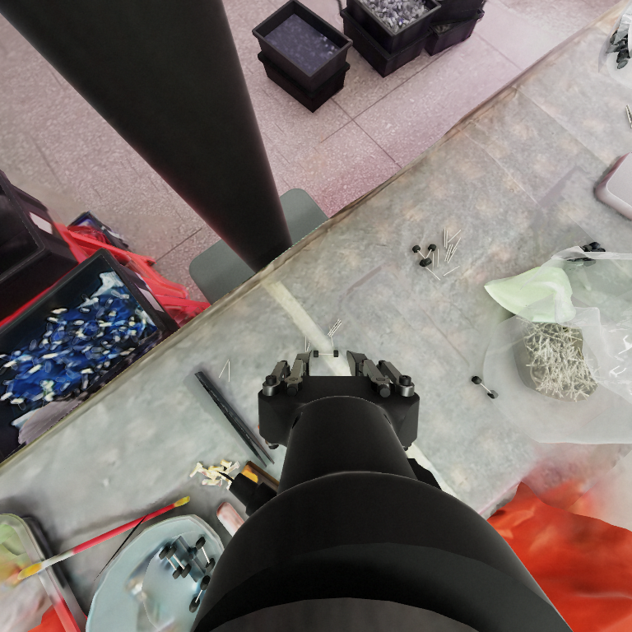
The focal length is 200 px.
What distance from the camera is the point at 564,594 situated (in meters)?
0.164

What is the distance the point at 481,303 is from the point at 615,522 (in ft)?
0.881

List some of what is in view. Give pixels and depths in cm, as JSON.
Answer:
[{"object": "clear bag", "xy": [543, 369], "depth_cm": 16.7}, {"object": "black tweezers", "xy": [239, 426], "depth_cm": 23.5}, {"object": "black crate", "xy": [307, 80], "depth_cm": 102.5}, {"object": "grey tray", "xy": [31, 536], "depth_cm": 20.8}]

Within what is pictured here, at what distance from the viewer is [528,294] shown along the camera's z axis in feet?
0.759

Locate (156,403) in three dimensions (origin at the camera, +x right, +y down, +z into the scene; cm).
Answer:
(-19.3, 10.6, 24.3)

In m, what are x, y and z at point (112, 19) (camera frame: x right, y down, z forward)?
(-0.107, -0.156, 0.105)

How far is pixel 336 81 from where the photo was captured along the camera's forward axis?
3.683ft

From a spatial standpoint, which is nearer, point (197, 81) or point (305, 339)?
point (197, 81)

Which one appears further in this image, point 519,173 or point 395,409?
point 519,173

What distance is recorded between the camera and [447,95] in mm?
1144

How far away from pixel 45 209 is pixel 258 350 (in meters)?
0.888

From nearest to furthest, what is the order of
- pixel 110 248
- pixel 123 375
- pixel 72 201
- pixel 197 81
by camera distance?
pixel 197 81 < pixel 123 375 < pixel 110 248 < pixel 72 201

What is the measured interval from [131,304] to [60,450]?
1.204ft

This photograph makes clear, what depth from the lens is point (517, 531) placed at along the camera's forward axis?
20.1 cm

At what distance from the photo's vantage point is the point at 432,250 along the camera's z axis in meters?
0.254

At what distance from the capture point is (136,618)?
0.211 metres

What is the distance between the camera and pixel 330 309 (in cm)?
25.2

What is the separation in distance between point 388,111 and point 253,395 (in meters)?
1.631
